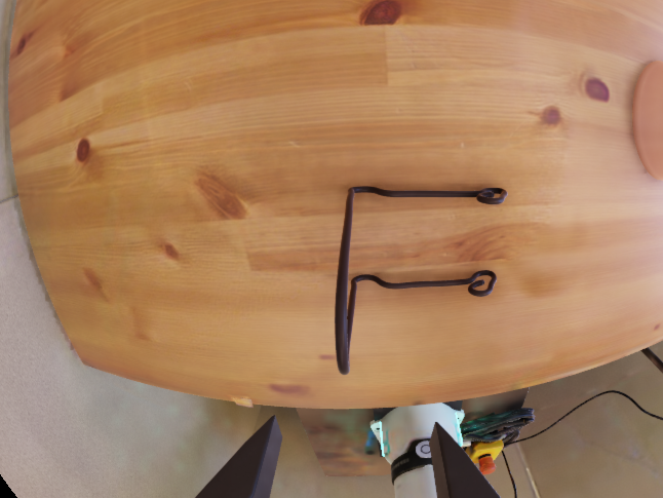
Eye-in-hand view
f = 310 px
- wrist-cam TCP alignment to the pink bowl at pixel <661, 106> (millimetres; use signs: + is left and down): (-267, -143)
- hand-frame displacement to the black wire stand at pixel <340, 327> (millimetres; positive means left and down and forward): (+6, -27, +30)
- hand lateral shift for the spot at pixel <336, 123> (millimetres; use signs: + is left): +18
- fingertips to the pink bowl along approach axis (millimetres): 131
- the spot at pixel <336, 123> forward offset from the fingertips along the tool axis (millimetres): 160
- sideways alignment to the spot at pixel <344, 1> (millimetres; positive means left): +12
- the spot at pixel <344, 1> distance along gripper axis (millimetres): 159
